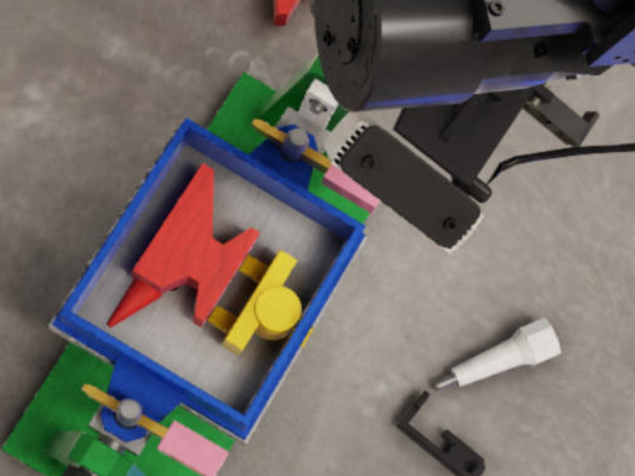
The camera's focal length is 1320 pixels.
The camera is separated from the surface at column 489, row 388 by 0.746 meters.
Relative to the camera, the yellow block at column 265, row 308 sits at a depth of 0.627 meters.
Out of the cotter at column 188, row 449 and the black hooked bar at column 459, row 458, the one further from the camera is the black hooked bar.
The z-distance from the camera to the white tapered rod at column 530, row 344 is 0.732 meters.
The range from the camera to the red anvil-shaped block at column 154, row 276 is 0.626 meters.
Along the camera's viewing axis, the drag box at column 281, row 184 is 0.640 meters out.
